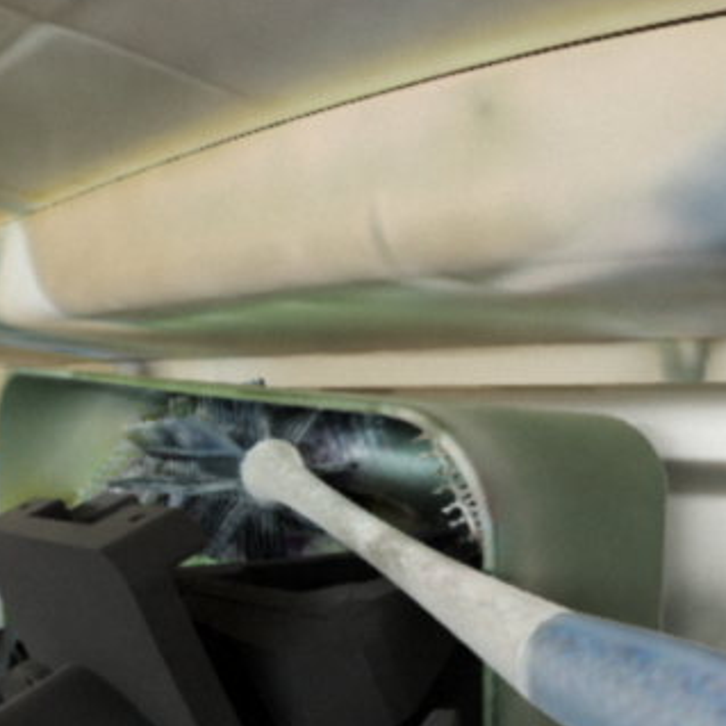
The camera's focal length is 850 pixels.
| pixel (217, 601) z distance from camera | 14.2 cm |
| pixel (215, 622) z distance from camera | 13.3 cm |
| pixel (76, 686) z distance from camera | 11.9 cm |
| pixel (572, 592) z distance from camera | 13.7 cm |
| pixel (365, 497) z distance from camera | 22.3 cm |
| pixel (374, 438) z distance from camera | 22.1 cm |
